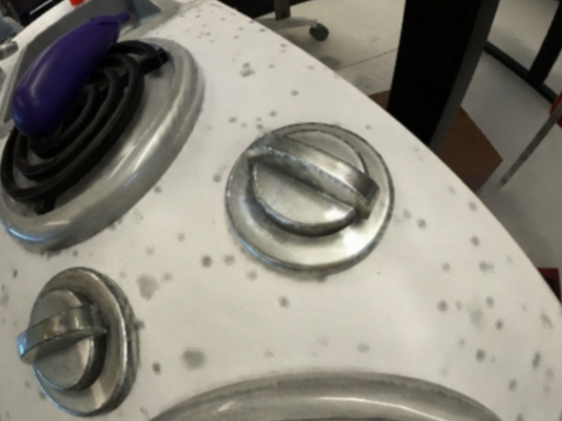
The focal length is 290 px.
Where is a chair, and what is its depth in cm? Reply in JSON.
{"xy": [1, 28], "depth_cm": 95.1}
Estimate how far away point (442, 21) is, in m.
0.197
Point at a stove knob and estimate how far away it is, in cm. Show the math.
Location: (324, 195)
Opposite edges: (252, 187), (371, 179)
Size in pixels = sqrt((371 - 252)^2 + (187 - 179)^2) = 119 px
True size ≈ 3.3 cm
Depth = focal length * true size / size in pixels = 290 * 3.3 / 119 = 8.0 cm
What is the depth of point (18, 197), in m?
0.089
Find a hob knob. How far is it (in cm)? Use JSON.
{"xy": [55, 341], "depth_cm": 6.1}
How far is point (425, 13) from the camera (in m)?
0.208
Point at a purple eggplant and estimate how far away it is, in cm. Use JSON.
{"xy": [74, 58], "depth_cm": 9.6}
